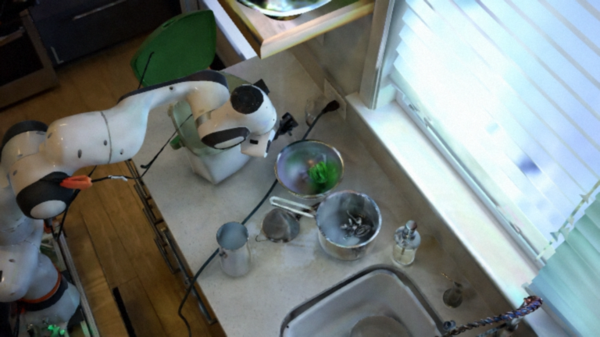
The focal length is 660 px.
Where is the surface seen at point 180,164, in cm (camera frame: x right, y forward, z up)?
(-35.6, 195.5, 1.0)

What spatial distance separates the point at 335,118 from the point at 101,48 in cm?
181.7

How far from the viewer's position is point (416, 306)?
1742 millimetres

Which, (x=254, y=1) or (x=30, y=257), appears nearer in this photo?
(x=254, y=1)

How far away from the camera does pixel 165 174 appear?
6.354 ft

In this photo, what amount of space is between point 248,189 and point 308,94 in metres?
0.40

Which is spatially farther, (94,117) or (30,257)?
(30,257)

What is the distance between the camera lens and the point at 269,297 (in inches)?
68.09

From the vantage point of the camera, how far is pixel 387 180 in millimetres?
1934

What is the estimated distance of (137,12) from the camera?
10.691 ft

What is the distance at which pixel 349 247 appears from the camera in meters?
1.69

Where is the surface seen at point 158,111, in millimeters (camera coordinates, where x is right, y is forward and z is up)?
(-445, 2064, 178)

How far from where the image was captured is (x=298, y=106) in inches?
82.00

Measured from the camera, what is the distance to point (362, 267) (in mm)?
1779

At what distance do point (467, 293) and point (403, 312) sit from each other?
0.19 meters

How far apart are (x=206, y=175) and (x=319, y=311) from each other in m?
0.50

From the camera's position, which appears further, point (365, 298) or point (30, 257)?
point (365, 298)
